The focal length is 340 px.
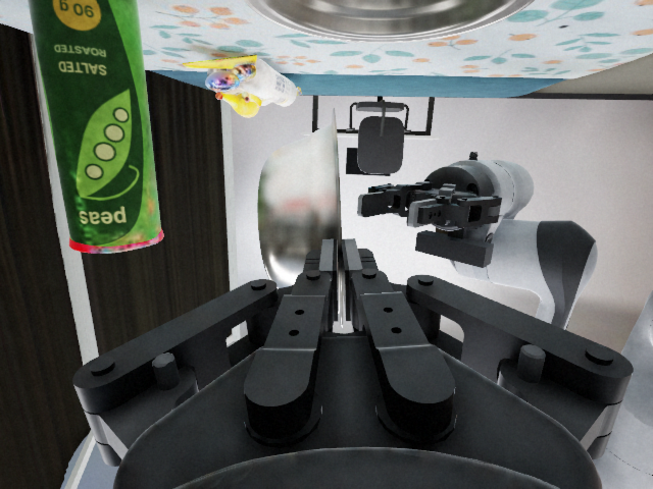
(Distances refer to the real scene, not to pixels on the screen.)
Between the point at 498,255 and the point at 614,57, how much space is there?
264 millimetres

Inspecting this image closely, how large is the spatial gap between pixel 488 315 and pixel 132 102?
275mm

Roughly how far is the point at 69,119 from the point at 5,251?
595 millimetres

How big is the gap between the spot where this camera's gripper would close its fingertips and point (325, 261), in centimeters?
2.5

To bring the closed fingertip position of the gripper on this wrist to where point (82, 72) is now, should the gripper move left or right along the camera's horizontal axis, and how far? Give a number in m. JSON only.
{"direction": "left", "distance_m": 0.170}

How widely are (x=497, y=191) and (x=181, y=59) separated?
1.518ft

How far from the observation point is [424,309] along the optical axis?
110mm

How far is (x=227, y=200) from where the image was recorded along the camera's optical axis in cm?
128.5

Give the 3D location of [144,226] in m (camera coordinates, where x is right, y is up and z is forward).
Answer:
(-0.147, 0.014, 0.277)

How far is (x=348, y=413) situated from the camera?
0.217 feet

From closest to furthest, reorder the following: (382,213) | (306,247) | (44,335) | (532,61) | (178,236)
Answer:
(306,247), (382,213), (532,61), (44,335), (178,236)

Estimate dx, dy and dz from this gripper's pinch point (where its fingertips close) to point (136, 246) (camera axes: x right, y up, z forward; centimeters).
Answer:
(-15.7, 0.8, 11.5)

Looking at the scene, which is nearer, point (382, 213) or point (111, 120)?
point (111, 120)

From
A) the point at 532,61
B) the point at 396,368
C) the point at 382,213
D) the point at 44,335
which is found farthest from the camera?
the point at 44,335

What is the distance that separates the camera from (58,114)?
0.776ft

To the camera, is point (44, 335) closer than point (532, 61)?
No

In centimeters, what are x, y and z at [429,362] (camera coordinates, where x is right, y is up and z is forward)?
(2.0, -2.3, 6.6)

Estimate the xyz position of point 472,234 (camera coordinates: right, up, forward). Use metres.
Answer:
(0.185, 0.012, 0.433)

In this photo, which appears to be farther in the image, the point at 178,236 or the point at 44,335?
the point at 178,236

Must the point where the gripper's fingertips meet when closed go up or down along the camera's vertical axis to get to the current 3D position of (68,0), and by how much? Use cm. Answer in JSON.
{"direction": "up", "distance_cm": 16.4}

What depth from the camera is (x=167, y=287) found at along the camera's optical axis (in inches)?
43.30

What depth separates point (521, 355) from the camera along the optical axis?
0.080m

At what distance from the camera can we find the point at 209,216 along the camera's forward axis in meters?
1.226

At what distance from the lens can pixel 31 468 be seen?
675mm

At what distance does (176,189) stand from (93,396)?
1102mm

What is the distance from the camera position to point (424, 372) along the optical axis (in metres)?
0.064

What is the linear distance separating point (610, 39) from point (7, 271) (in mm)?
963
